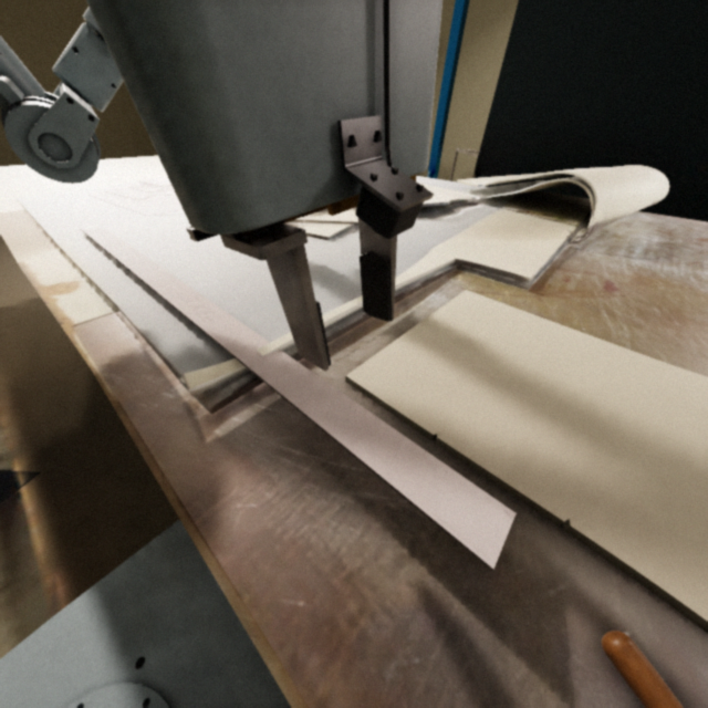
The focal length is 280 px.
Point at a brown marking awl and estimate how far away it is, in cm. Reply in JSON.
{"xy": [636, 667], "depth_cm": 14.9}
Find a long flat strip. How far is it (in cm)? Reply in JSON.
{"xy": [319, 405], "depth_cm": 25.5}
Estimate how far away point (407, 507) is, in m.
0.222
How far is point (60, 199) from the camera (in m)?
0.862
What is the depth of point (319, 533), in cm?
20.6
